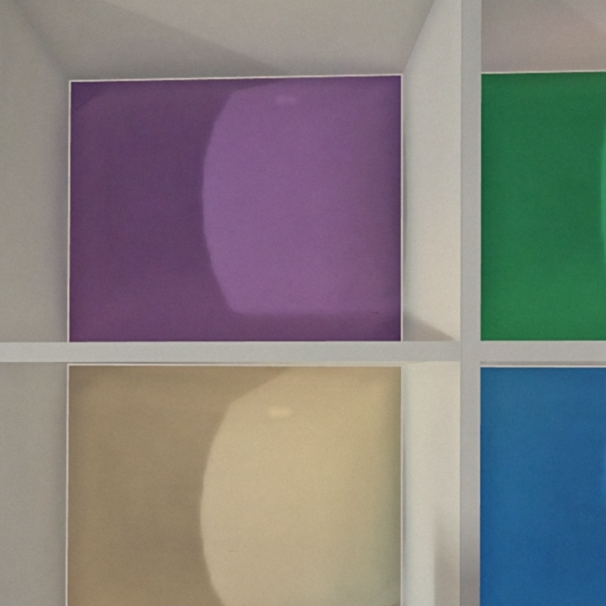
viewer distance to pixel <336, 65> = 9.5 centimetres
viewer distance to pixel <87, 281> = 9.0 centimetres
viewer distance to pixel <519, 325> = 9.3 centimetres
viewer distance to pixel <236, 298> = 8.7 centimetres
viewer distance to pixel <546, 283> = 8.9 centimetres
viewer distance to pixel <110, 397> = 8.9 centimetres
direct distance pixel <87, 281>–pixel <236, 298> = 1.7 centimetres
